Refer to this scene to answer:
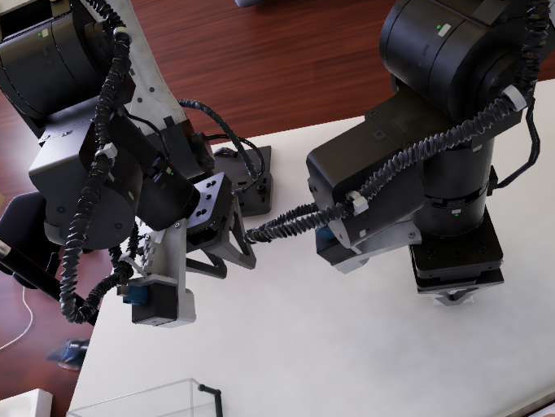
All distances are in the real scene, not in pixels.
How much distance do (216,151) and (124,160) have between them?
38.3cm

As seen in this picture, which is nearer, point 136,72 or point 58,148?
point 58,148

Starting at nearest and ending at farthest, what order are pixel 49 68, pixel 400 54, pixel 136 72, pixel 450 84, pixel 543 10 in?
pixel 543 10, pixel 450 84, pixel 400 54, pixel 49 68, pixel 136 72

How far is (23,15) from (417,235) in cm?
34.2

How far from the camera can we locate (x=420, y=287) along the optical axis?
36.5cm

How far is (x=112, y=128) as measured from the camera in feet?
1.157

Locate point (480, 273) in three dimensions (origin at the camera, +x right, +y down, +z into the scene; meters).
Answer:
(0.167, 0.054, 0.363)

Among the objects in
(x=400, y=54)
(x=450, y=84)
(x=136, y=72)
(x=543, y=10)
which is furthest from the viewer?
(x=136, y=72)

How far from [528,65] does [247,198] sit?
441mm

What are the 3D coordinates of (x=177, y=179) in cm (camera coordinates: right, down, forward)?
(-8.8, -2.5, 39.6)

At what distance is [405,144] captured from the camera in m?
0.269

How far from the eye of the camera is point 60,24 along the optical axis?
312 millimetres

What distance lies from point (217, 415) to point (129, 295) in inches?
6.60

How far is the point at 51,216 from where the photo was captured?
29.7 centimetres

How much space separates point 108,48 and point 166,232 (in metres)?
0.155

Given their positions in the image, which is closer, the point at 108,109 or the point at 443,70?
the point at 443,70

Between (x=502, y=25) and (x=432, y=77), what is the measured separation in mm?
38

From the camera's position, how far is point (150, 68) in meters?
0.508

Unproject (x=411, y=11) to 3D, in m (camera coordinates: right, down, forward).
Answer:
(0.074, -0.108, 0.256)

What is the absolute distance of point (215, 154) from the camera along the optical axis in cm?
71.0

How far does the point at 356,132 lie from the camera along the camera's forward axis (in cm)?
28.9

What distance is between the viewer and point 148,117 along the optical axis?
51.4 centimetres

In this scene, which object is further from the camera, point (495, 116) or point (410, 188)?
point (410, 188)
